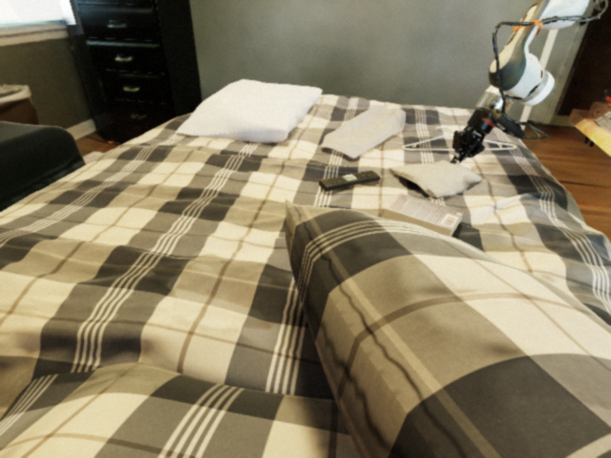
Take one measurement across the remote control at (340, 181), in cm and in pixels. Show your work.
Physical size ≈ 18.8 cm
Edges: (319, 186), (378, 175)
Apparent size = √((378 - 319)² + (186 - 175)²) = 60 px
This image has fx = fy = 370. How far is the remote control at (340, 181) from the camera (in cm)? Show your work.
Depth = focal length · physical size / apparent size = 370 · 18.8 / 60 = 115.9 cm
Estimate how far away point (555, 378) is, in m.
0.238
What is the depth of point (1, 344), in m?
0.571
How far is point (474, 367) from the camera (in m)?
0.241
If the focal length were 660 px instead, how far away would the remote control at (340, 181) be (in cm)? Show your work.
Depth = focal length · physical size / apparent size = 660 · 18.8 / 60 = 206.8 cm
